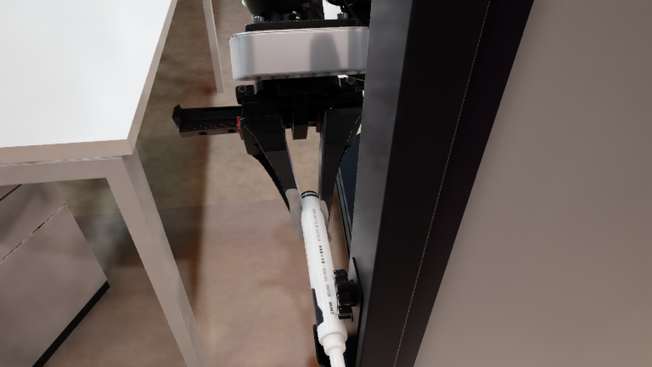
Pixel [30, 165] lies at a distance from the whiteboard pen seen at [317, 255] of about 467 millimetres.
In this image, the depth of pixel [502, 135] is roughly 147 millimetres.
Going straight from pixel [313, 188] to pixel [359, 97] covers 1261 millimetres.
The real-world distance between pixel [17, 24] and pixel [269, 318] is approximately 868 millimetres.
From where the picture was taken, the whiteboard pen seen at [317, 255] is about 250 millimetres away.
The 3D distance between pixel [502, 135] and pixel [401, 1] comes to 64 millimetres.
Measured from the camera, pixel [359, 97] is 300 millimetres away.
